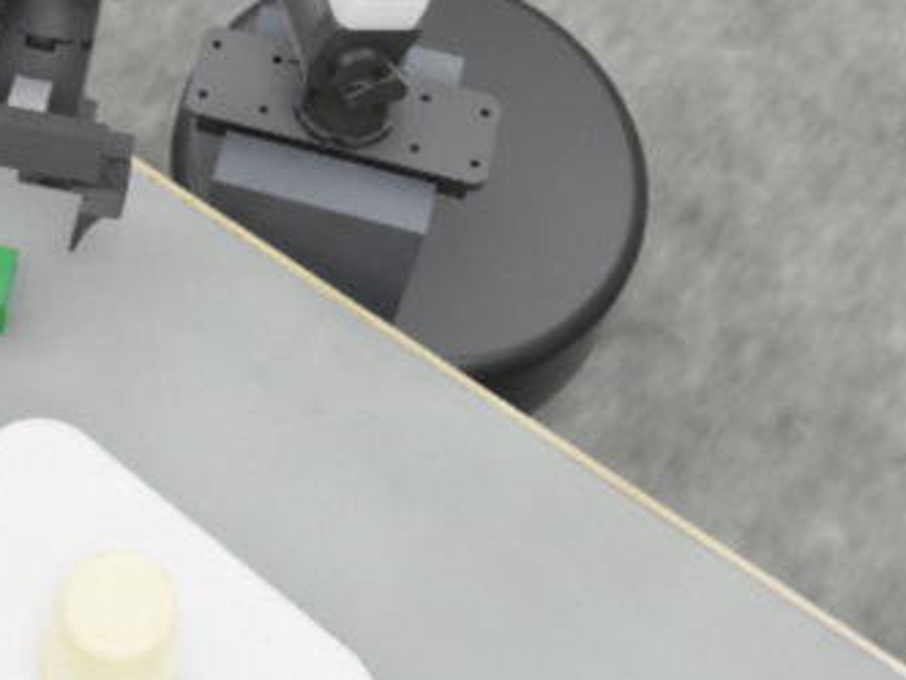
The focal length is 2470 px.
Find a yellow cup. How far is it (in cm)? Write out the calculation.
Pixel: (118, 596)
Edge pixels: (38, 640), (182, 640)
Size in pixels = 182 - 38 = 144 px
Physical size ≈ 7.6 cm
Distance from the camera = focal length * physical size / size in pixels = 2470 * 7.6 / 144 = 130.4 cm
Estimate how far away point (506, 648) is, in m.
1.431
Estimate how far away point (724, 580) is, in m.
1.479
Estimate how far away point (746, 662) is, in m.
1.452
